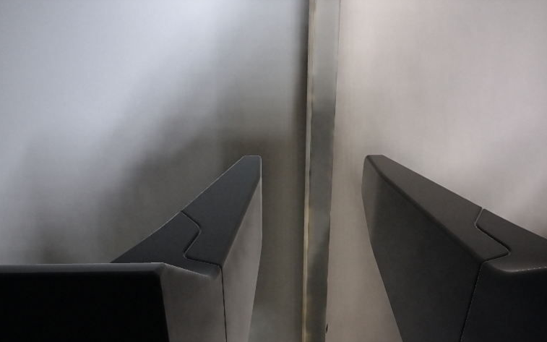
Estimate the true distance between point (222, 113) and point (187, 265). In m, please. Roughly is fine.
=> 0.07m.
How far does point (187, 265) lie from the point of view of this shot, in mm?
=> 60mm.
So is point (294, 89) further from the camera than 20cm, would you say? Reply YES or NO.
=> NO.
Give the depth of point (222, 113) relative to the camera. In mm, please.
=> 129mm.
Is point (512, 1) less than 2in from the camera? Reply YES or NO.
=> NO.
